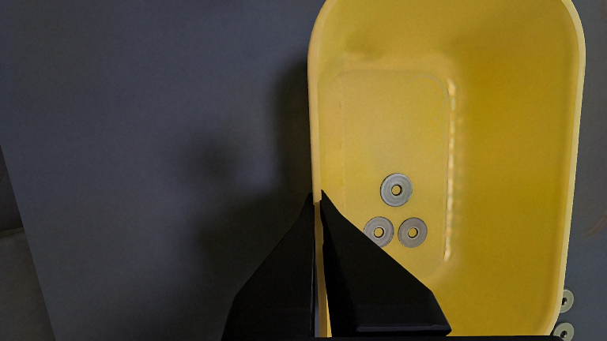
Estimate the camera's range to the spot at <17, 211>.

approx. 404 mm

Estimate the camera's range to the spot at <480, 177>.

approx. 154 mm

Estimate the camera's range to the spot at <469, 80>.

approx. 154 mm

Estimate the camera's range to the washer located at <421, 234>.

approx. 173 mm

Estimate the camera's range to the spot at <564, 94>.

approx. 109 mm

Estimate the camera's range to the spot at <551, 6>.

approx. 101 mm

